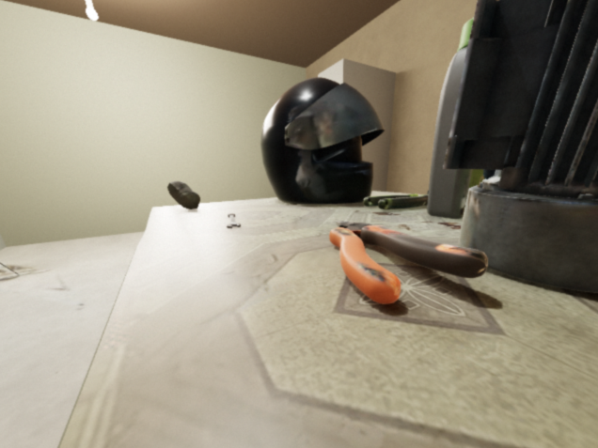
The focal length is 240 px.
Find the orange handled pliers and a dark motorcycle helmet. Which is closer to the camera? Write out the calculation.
Orange handled pliers: pixel (434, 253), depth ≈ 15.0 cm
Dark motorcycle helmet: pixel (337, 124), depth ≈ 48.1 cm
Compare the depths: 15.0 < 48.1
Closer to the camera: orange handled pliers
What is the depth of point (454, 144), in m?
0.170
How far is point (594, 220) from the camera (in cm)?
13.1
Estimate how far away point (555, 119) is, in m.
0.139
